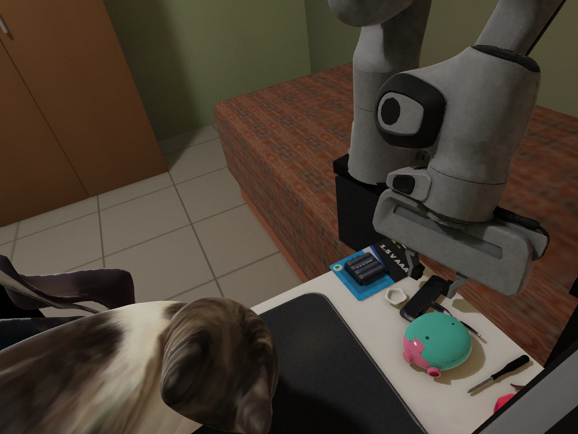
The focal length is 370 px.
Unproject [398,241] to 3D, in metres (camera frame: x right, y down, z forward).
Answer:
(0.151, 0.033, 0.515)

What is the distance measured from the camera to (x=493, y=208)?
421 mm

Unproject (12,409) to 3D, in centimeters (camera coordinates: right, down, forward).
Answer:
(-23.7, 16.5, 32.0)

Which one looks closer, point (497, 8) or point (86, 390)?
point (86, 390)

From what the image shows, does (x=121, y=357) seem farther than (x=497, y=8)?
No

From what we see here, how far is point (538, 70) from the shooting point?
1.213ft

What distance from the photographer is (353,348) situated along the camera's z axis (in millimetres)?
472

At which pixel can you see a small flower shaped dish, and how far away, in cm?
(392, 296), 52.5 cm

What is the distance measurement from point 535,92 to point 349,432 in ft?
1.300

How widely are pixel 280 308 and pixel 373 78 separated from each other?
39.4cm

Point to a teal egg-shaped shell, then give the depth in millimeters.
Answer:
(443,339), 432 millimeters

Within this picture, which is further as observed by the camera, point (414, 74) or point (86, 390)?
point (414, 74)

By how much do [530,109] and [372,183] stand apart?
351 millimetres

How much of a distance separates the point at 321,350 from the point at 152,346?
0.217 metres

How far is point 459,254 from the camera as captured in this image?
1.488 ft

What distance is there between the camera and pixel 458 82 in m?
0.391

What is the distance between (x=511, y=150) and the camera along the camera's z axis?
0.391m

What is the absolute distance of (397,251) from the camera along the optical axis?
23.42 inches

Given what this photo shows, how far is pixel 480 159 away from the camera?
39.5 cm

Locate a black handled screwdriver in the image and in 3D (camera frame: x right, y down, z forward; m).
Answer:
(513, 365), at (0.255, 0.169, 0.423)
